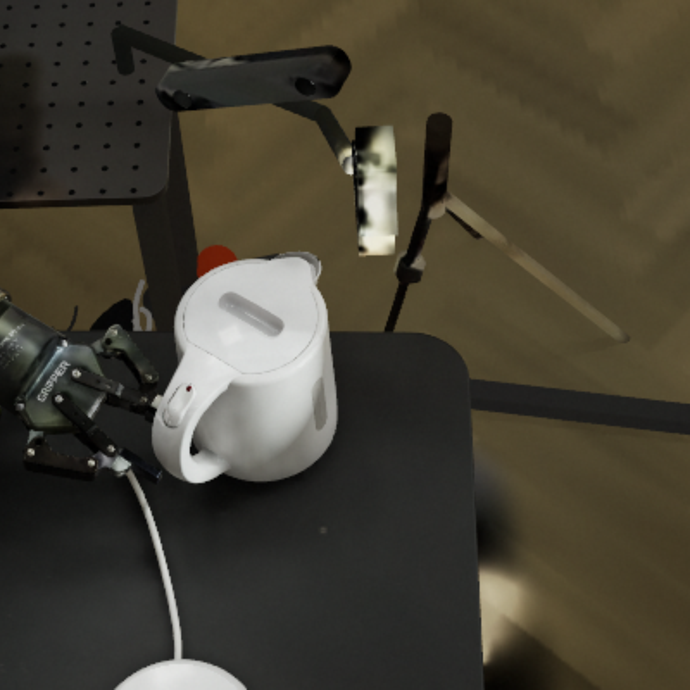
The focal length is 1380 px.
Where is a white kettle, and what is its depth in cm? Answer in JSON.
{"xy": [269, 380], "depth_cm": 107.1}
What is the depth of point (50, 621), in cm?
112.8
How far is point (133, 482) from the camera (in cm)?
119.5
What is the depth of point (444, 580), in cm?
113.8
